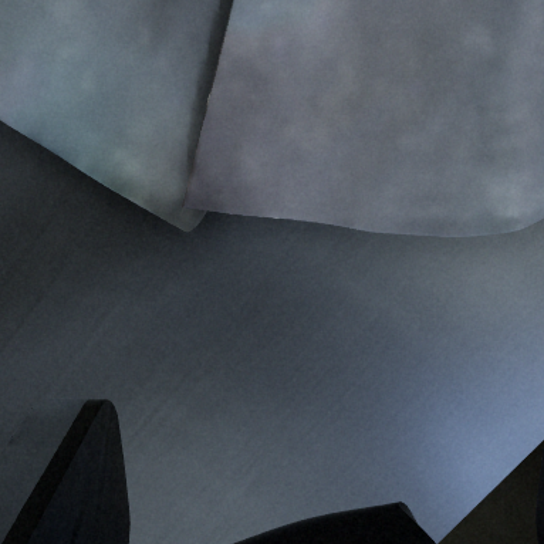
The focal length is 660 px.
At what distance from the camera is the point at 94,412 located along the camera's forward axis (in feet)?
0.212

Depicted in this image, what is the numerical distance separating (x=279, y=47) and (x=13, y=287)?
0.384 feet

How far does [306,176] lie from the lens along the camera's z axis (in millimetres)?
176

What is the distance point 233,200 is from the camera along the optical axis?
0.181m

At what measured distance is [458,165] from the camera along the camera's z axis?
166 mm

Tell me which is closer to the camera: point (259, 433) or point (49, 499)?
point (49, 499)

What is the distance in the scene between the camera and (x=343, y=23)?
6.27 inches

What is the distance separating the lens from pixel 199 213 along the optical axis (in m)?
0.187

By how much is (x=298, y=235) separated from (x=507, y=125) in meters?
0.073

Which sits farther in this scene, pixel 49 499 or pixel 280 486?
pixel 280 486

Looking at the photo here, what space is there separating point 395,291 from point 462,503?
8.5 centimetres

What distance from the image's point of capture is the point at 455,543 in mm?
1363

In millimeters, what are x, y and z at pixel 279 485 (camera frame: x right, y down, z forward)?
(3, 74, 238)

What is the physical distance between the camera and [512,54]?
153 mm

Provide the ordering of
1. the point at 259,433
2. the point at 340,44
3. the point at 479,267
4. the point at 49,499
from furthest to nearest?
1. the point at 259,433
2. the point at 479,267
3. the point at 340,44
4. the point at 49,499

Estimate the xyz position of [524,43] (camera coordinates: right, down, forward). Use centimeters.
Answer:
(6.1, -5.5, 15.2)

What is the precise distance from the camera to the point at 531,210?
0.173 metres

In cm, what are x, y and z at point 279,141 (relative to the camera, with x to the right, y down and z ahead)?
(0.2, -3.5, 17.2)

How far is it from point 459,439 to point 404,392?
0.027 meters

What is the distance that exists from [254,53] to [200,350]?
101 millimetres

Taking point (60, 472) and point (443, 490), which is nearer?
point (60, 472)

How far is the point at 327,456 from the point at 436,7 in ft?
0.500

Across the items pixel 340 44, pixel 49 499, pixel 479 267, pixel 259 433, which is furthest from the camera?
pixel 259 433
